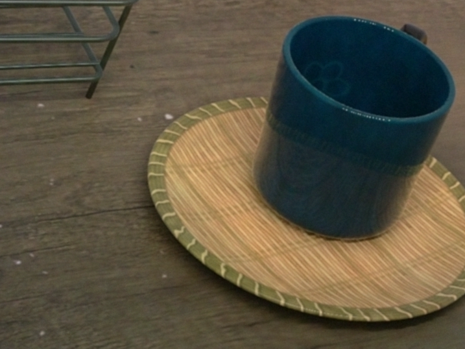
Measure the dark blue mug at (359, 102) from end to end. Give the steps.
Actual size: about 11.8 cm
Edge pixels: (326, 236), (380, 22)
Apparent size = sqrt((380 - 326)^2 + (236 - 22)^2) = 221 px
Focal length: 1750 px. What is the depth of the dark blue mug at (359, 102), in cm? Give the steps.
Distance = focal length * actual size / apparent size = 1750 * 11.8 / 221 = 93.4 cm
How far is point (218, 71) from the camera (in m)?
1.017
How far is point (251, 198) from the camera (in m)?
0.910
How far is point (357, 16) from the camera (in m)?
1.113
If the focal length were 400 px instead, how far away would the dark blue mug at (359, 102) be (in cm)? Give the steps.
Distance = focal length * actual size / apparent size = 400 * 11.8 / 221 = 21.4 cm
